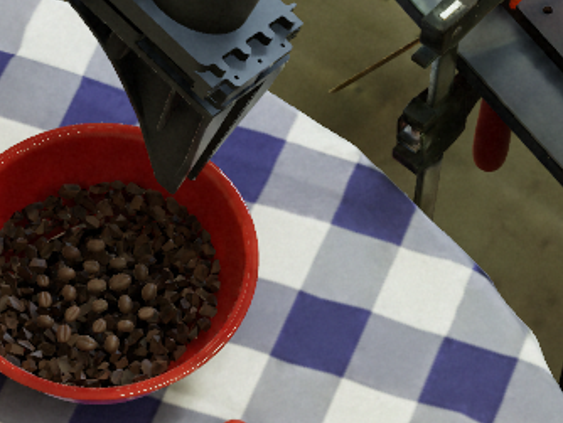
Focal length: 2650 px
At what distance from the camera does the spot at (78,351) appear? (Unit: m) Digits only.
1.38
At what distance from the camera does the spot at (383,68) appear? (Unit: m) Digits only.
2.39
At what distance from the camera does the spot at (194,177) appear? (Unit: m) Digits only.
1.34
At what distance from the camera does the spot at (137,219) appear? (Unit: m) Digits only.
1.41
